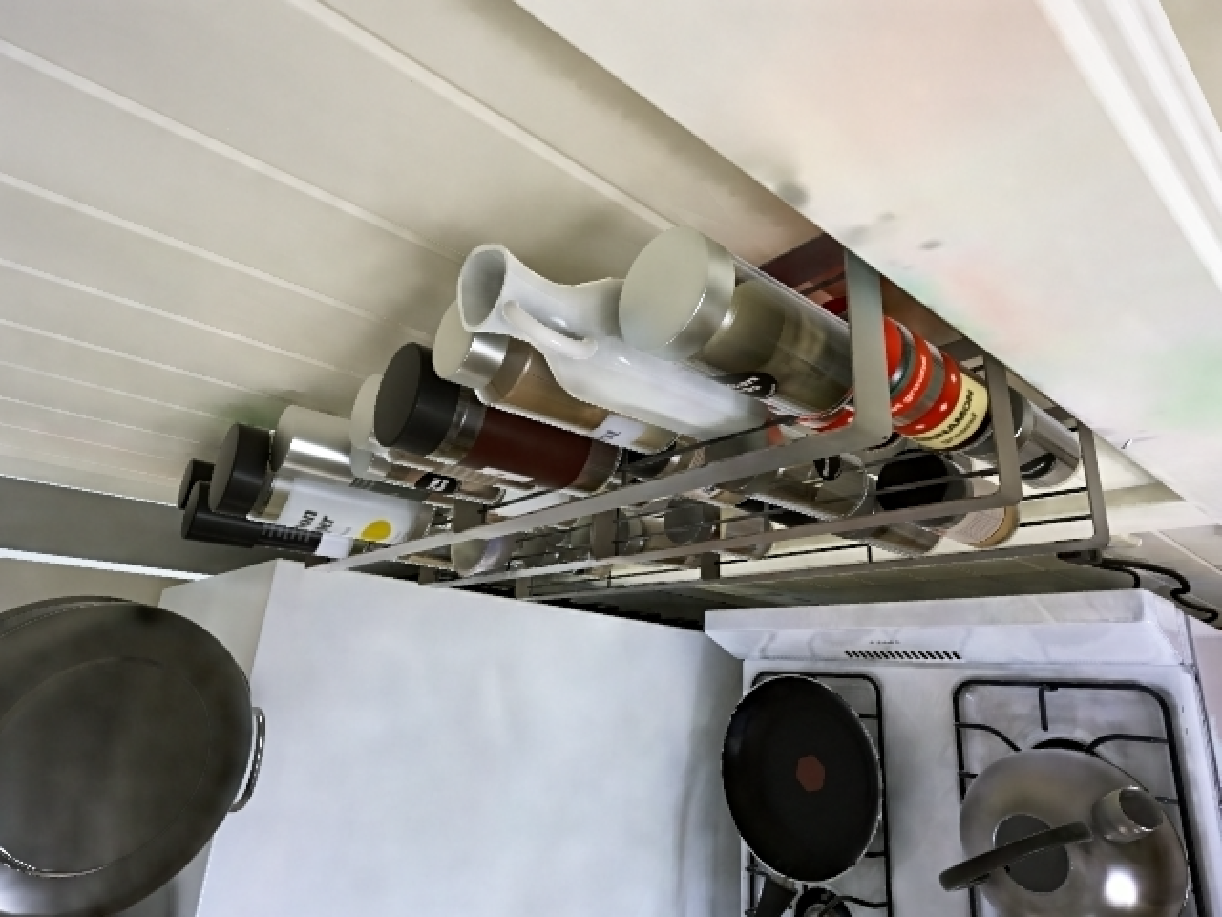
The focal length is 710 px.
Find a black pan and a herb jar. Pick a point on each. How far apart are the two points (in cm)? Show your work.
Black pan: at (823, 822), depth ≈ 98.1 cm
Herb jar: at (713, 335), depth ≈ 23.1 cm
Gap across the image ≈ 60.6 cm
Depth gap = 98.1 − 23.1 = 75.0 cm
Distance = √(gap across the image² + depth gap²) = √(60.6² + 75.0²) = 96.4 cm
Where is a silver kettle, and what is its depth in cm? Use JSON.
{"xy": [1032, 803], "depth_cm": 69.4}
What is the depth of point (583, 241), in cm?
30.9
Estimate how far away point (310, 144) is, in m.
0.261
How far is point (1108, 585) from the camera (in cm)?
104.6
